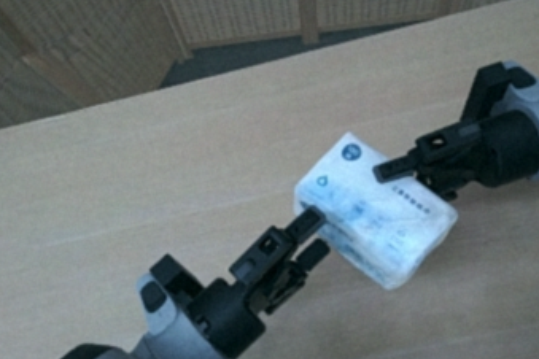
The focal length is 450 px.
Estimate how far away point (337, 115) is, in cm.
76.0
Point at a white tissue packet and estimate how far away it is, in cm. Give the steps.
Pixel: (411, 221)
Endpoints: (313, 167), (427, 254)
Apparent size = √((427 - 313)² + (254 - 167)²) = 143 px
Real size ≈ 14.5 cm
Distance = focal length × real size / apparent size = 450 × 14.5 / 143 = 45.6 cm
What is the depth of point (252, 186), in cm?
73.7
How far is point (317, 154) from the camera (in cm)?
73.9
